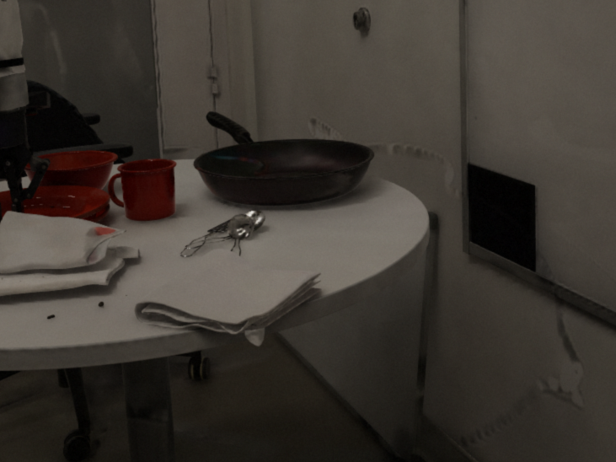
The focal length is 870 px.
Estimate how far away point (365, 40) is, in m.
2.077
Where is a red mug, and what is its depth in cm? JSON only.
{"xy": [149, 192], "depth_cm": 134.0}
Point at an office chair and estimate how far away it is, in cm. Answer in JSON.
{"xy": [71, 449], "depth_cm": 201.7}
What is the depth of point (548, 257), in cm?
148.9
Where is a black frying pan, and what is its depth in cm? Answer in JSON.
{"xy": [225, 176], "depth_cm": 138.4}
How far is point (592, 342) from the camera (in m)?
1.419
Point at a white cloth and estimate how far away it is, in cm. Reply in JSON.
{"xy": [66, 265], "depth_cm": 106.9}
